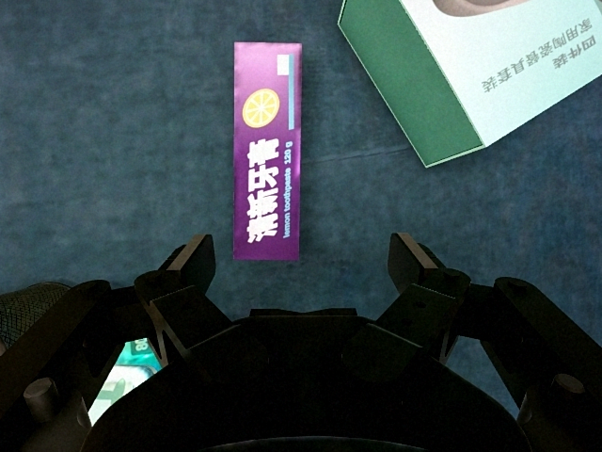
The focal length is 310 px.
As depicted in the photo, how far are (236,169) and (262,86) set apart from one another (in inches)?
2.91

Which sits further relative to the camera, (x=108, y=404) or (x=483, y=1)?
(x=108, y=404)

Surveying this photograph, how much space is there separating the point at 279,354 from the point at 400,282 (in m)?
0.078

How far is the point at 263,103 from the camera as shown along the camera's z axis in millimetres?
259

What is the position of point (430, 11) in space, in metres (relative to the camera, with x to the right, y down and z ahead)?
(0.085, -0.141, 0.201)

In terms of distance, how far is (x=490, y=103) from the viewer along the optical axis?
0.672ft

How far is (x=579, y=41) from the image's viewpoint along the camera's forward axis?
20.5cm

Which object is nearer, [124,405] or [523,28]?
[124,405]

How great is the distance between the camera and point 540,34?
8.04 inches

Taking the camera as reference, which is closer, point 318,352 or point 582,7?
point 318,352

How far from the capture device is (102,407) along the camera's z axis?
0.252 meters

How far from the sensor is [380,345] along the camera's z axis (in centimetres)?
6.4

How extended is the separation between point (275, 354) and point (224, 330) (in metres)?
0.013

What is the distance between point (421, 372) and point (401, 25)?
0.758 ft

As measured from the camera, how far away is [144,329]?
0.103 m

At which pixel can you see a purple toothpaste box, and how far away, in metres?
(255, 149), 0.260 metres

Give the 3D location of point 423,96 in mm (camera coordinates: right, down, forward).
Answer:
(95, -100, 238)

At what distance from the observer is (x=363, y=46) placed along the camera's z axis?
27.6cm
